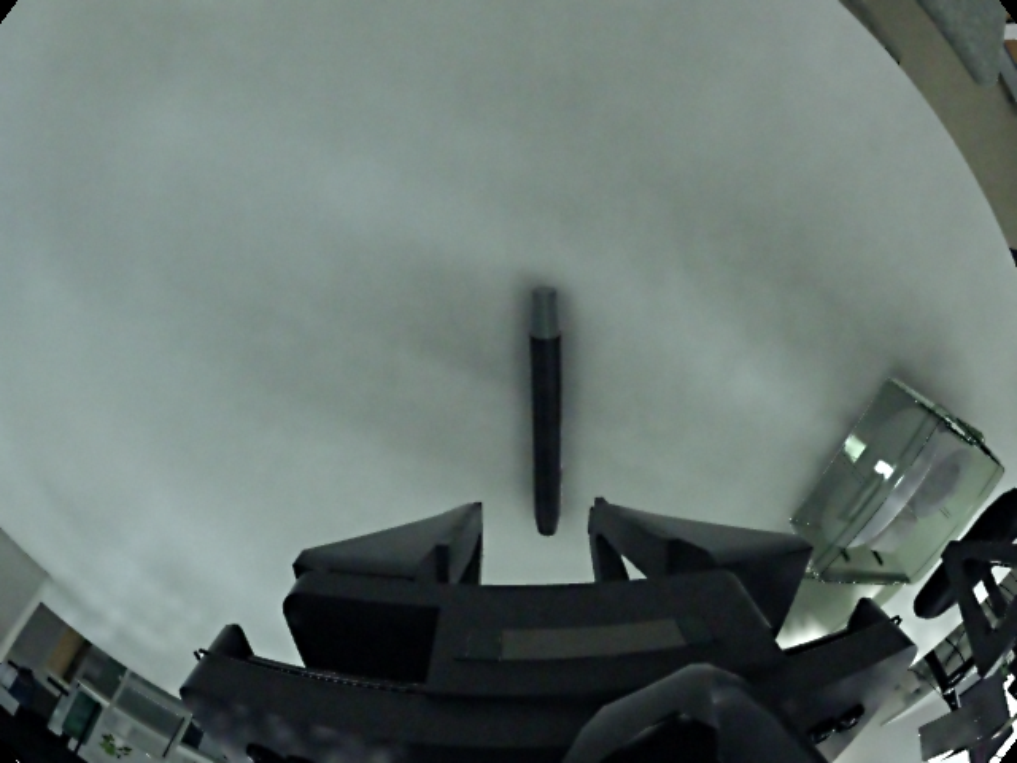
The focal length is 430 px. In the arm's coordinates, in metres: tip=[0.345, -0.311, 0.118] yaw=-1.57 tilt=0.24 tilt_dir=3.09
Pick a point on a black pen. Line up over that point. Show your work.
Black pen: at (550, 382)
Going straight down, the gripper lands at: (531, 421)
Gap right in the image ≈ 0.007 m
Gap up in the image ≈ 0.026 m
Image right, in the arm's axes = (cos(yaw), sin(yaw)) = (cos(-1.57), sin(-1.57)) = (0.001, -1.000)
Image up, in the arm's axes = (-sin(yaw), cos(yaw)) = (1.000, 0.001)
Move = gap right · image right + gap up · image up = 0.007 · (0.001, -1.000) + 0.026 · (1.000, 0.001) = (0.026, -0.007) m
Target = tip + move = (0.345, -0.311) + (0.026, -0.007) = (0.371, -0.318) m
Length of the move = √(0.026² + (-0.007)²) = 0.027 m
Lined up before moving (within 0.02 m)? 0.027 ≥ 0.02, so no
